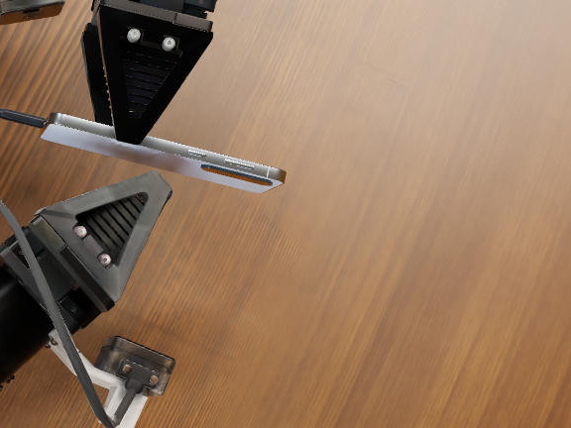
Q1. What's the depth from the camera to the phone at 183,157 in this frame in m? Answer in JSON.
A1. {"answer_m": 1.03}

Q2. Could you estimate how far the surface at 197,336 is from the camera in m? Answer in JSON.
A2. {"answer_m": 1.22}

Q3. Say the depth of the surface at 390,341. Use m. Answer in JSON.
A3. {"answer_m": 1.23}

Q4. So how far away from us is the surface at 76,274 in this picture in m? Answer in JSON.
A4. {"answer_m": 0.97}

